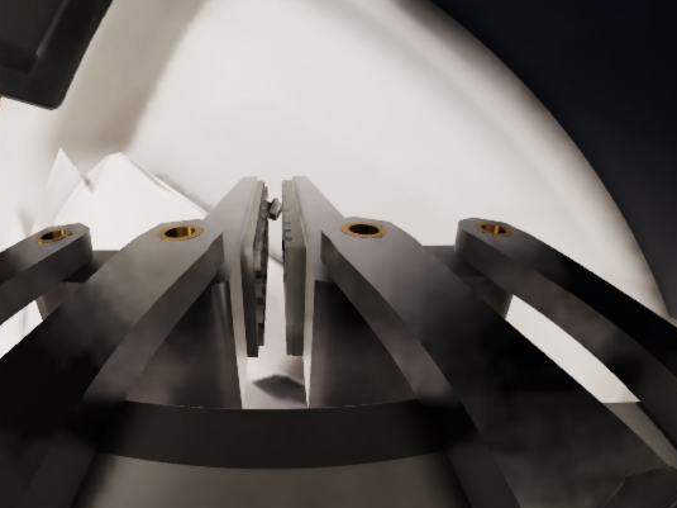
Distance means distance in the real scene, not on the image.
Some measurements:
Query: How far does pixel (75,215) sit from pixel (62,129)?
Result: about 10.9 cm
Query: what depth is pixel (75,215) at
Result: about 17.9 cm
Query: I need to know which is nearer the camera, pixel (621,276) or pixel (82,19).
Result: pixel (82,19)
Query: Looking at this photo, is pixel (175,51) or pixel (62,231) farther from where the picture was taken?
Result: pixel (175,51)
